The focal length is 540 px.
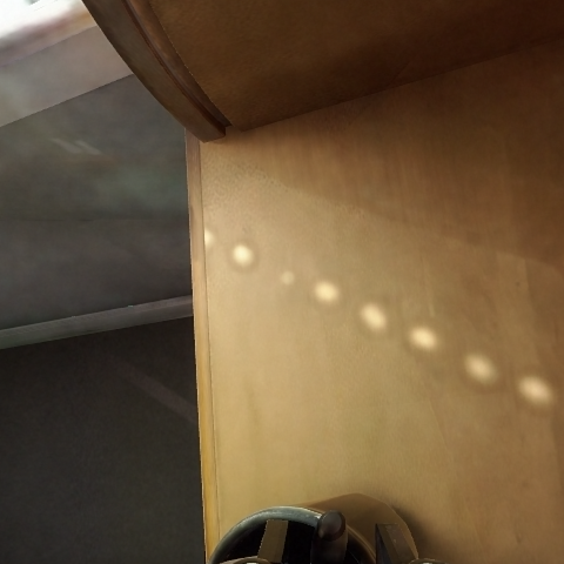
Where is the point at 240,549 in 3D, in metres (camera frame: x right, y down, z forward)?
(-0.017, 0.110, 0.216)

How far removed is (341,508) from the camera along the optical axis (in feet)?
0.705

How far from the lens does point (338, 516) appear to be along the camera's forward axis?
15.7cm

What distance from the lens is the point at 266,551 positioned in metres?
0.143

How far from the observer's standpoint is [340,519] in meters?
0.157

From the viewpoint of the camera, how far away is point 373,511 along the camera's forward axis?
22.7 centimetres

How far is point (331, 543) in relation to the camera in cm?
15.8

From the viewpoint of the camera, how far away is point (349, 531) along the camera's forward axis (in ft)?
0.621

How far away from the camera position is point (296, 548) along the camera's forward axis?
26.7 cm

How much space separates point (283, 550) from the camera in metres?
0.146
